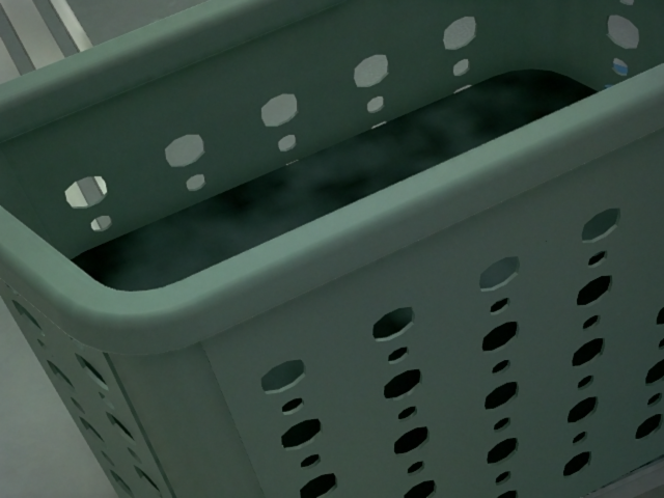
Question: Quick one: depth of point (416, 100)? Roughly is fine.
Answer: 29 inches

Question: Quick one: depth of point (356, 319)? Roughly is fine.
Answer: 23 inches

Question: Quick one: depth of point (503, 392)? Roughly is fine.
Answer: 26 inches

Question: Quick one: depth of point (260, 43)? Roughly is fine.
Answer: 27 inches

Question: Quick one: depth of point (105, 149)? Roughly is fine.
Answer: 26 inches

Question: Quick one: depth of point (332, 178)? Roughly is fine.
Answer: 27 inches

